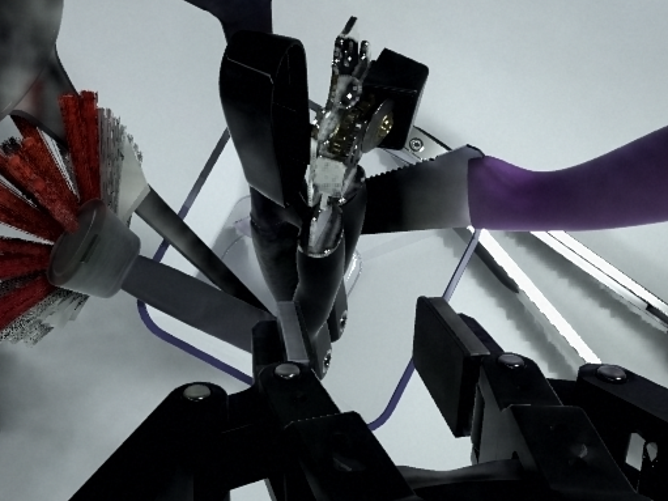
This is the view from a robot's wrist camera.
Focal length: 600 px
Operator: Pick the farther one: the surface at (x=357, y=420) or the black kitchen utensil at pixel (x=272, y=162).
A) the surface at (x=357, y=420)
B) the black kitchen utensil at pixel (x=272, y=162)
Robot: B
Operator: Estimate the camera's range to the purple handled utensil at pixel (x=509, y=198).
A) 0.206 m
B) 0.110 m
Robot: A
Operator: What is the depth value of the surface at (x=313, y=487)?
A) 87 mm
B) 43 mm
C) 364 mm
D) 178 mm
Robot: A
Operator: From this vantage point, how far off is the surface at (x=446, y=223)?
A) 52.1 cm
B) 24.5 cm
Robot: B
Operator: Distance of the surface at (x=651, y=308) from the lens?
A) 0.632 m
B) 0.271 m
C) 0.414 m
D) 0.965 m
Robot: C
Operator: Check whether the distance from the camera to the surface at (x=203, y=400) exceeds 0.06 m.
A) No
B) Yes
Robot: B
